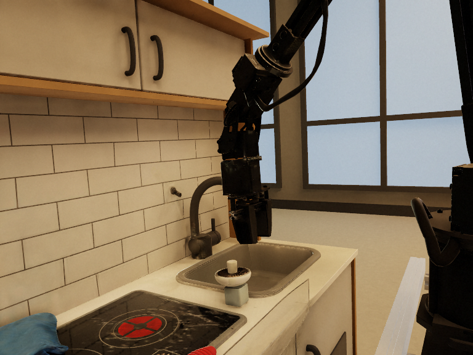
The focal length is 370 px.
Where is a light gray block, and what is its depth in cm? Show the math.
Position in the image: (235, 297)
Edge pixels: (224, 296), (248, 294)
Span in the image = sqrt((248 - 224)^2 + (296 - 294)^2) = 24 px
Physical span: about 3.1 cm
Distance from the camera = focal length * physical span / span in the image = 370 * 3.1 / 24 = 47.8 cm
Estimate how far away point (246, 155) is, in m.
0.465
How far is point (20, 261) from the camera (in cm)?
44.7
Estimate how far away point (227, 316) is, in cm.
45.2
